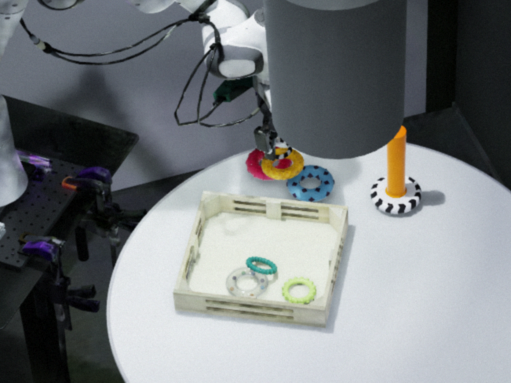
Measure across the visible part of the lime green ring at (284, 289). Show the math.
True size ≈ 6.4 cm
Edge pixels: (282, 290), (315, 290)
Apparent size = 315 - 282 = 33 px
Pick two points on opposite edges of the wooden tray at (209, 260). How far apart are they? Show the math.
True size ≈ 30.6 cm
Edge pixels: (186, 249), (339, 267)
Apparent size = √((339 - 186)² + (267 - 249)²) = 154 px
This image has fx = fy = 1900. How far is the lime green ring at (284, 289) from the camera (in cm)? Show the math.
Depth = focal length · true size / apparent size = 1900 · 6.4 / 33 = 368.5 cm
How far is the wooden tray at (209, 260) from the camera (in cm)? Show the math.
Depth = focal length · true size / apparent size = 1900 · 30.6 / 154 = 377.5 cm
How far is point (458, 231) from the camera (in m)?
3.83
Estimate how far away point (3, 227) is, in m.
3.85
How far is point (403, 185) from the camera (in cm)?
386.1
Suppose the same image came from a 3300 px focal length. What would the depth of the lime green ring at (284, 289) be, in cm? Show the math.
Depth = focal length · true size / apparent size = 3300 · 6.4 / 33 = 640.0 cm
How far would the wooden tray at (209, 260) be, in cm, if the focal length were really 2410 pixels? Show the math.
Depth = focal length · true size / apparent size = 2410 · 30.6 / 154 = 478.9 cm
